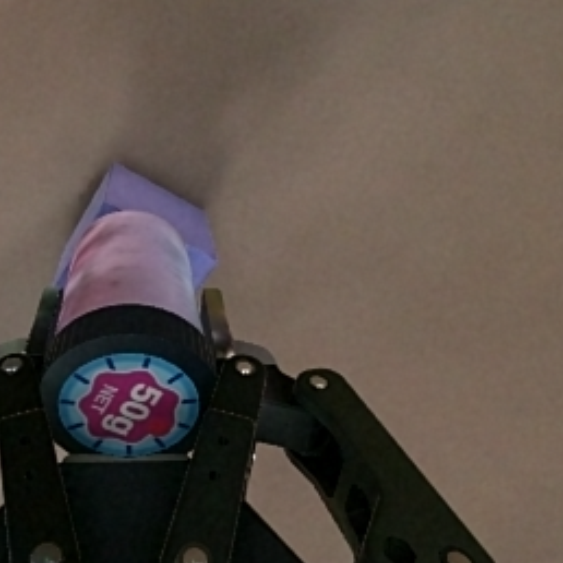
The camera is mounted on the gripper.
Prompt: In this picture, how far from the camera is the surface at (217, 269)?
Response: 0.299 metres

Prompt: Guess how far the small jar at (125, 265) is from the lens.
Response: 0.150 metres

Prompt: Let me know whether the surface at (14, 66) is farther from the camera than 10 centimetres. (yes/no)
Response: yes

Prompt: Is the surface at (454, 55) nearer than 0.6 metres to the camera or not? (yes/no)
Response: yes

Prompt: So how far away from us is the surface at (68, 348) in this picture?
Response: 0.120 metres

